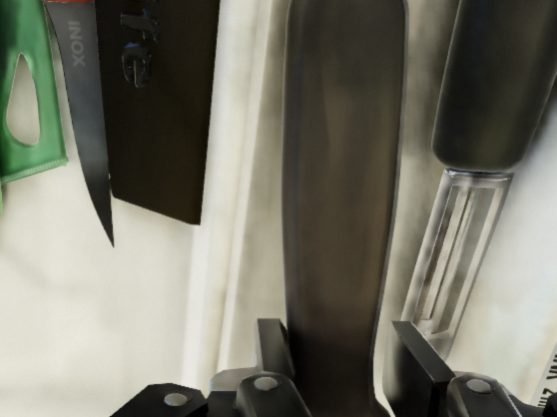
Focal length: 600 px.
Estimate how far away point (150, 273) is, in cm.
20.1
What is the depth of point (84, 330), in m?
0.212
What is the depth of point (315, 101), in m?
0.141
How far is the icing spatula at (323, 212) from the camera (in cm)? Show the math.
Actual span ≈ 2.9 cm
Endpoints: (280, 211), (396, 216)
Span in pixels = √((396 − 280)² + (216 − 211)²) = 116 px
Distance from the camera = focal length × actual span ÷ span in pixels = 600 × 2.9 ÷ 116 = 15.0 cm
